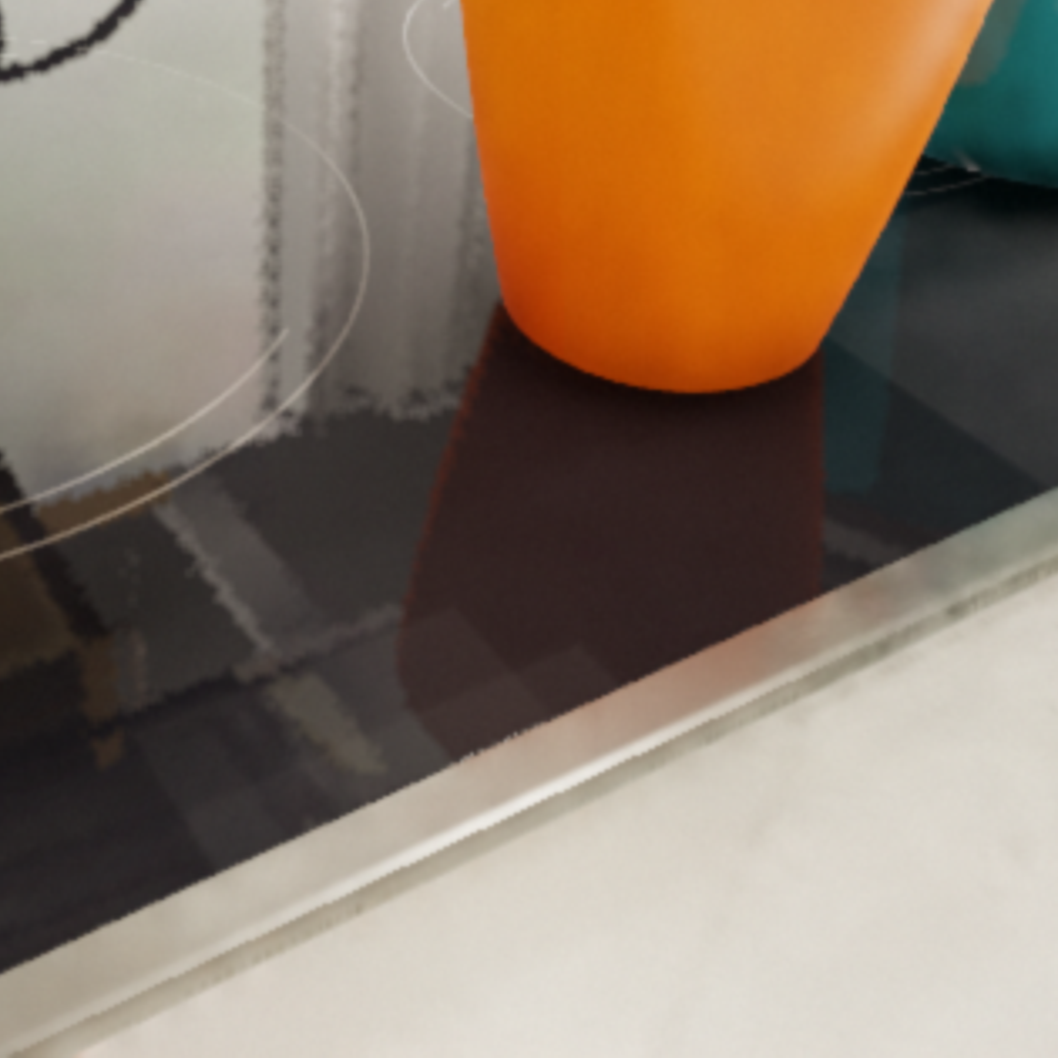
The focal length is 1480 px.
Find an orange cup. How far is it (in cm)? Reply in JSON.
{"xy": [720, 11], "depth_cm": 17.0}
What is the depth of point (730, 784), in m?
0.16
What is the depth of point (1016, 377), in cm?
22.3
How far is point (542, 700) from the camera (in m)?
0.16
